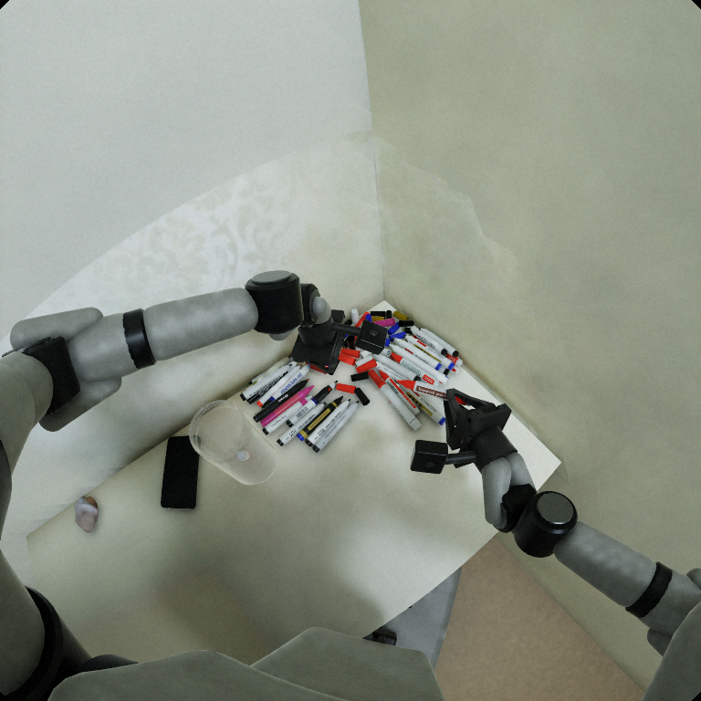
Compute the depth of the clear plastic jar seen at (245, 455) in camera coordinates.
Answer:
around 19.4 in
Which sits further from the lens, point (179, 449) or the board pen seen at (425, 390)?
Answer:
point (179, 449)
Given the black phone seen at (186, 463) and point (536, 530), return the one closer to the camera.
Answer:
point (536, 530)
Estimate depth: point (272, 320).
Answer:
around 14.2 in
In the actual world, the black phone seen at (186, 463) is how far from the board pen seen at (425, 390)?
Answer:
around 19.7 in
